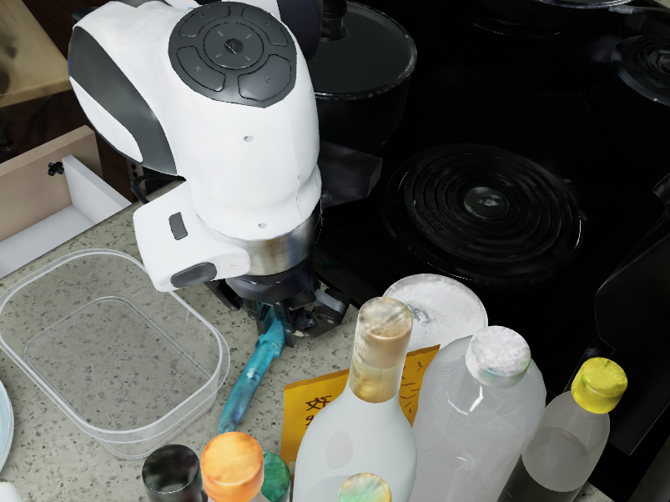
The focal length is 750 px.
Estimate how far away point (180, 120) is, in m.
0.422
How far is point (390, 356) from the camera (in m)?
0.392
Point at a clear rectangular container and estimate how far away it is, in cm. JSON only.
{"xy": [148, 403], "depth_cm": 64.7}
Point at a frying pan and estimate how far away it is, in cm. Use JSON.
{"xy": [522, 14], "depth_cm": 102.5}
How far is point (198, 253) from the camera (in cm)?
50.8
